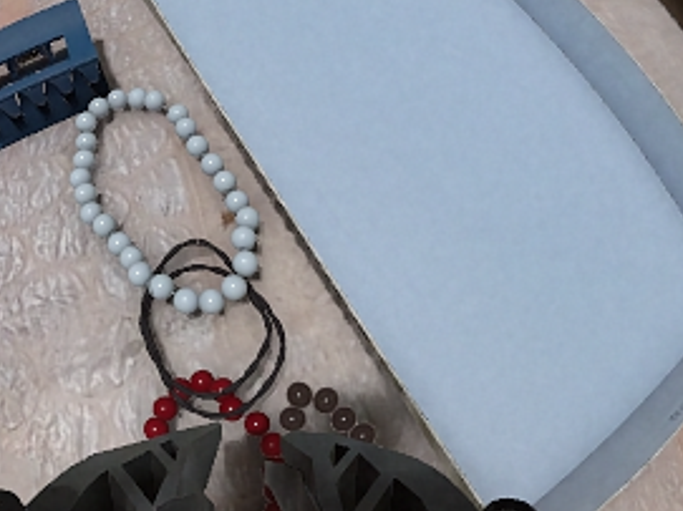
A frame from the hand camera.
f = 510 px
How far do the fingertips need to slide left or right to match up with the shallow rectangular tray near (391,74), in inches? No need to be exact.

right by 3 inches

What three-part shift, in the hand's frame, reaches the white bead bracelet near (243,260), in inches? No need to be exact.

left by 0 inches; up by 1 inch; forward by 3 inches

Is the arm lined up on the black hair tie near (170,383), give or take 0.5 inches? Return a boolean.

false

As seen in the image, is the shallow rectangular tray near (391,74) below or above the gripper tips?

above

